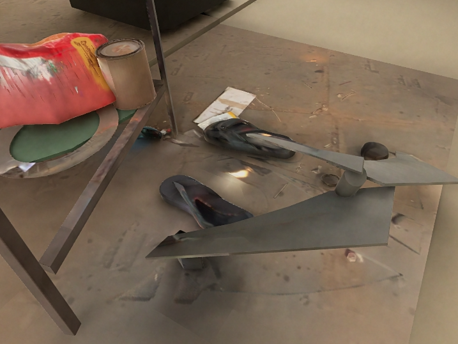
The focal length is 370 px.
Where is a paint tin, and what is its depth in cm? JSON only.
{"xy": [134, 84], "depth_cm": 83.1}
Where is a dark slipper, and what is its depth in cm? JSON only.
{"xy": [209, 207], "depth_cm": 84.8}
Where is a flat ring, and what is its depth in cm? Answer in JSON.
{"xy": [106, 113], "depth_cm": 84.6}
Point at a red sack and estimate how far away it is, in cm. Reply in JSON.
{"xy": [69, 70], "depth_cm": 78.5}
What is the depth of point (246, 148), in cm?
102.3
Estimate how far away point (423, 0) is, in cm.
200.2
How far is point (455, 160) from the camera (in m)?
1.024
